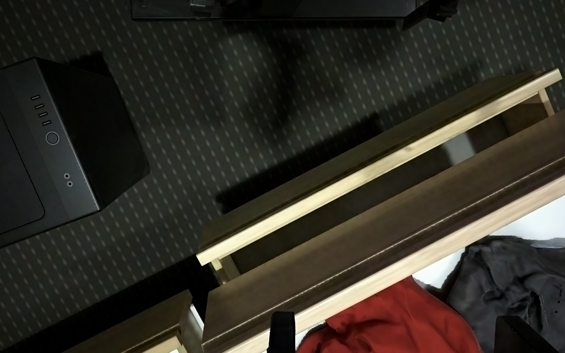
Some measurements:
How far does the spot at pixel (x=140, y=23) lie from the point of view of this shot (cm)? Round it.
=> It's 113cm away.
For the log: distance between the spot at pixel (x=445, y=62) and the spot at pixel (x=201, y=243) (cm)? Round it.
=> That's roughly 79cm.
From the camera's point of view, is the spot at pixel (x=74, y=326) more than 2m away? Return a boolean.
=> False
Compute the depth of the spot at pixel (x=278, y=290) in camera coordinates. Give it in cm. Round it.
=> Looks like 57cm.
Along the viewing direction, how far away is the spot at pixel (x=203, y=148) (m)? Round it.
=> It's 1.19m away.
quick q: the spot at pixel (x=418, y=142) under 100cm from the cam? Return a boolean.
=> True
